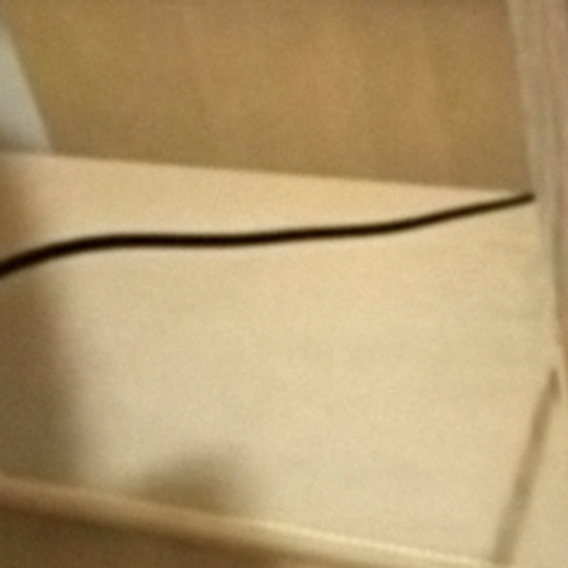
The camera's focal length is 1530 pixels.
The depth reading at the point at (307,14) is 75.8 cm.
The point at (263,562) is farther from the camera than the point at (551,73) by 20.0 cm.
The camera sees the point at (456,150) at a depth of 76.8 cm.
